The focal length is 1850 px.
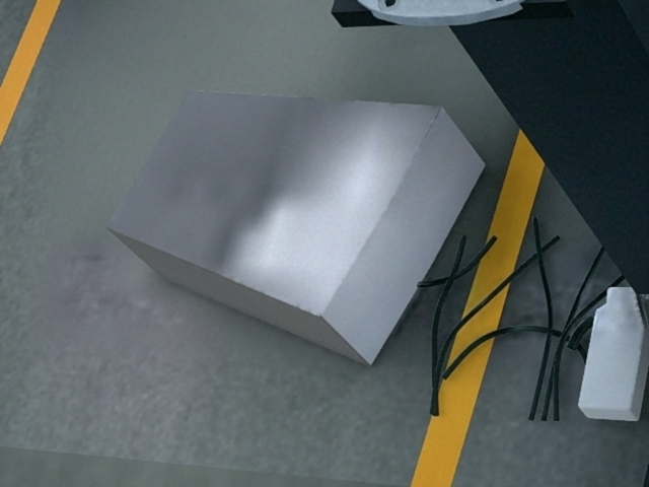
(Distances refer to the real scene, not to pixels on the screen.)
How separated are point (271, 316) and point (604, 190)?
0.66 meters

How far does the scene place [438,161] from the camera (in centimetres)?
205.6

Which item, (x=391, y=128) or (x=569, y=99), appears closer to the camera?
(x=569, y=99)

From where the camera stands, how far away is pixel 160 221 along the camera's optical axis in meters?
2.14

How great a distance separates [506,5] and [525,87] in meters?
0.24

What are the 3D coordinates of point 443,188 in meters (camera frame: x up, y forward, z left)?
(0.062, 2.078, -0.134)

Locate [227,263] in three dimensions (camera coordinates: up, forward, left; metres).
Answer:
(-0.022, 2.066, 0.108)

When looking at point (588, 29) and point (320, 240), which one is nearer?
point (588, 29)

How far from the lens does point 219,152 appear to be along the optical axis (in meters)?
2.15

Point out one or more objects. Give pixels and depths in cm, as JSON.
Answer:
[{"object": "gray box", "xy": [267, 238], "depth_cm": 205.7}]

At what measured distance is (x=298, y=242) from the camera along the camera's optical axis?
80.09 inches

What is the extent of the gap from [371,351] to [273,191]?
0.694 ft

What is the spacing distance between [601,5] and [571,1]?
125mm

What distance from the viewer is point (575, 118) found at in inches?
56.62

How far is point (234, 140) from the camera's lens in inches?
84.66

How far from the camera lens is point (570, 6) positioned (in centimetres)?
116.7

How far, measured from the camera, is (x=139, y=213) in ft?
7.10

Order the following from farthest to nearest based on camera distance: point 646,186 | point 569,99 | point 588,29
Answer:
1. point 646,186
2. point 569,99
3. point 588,29
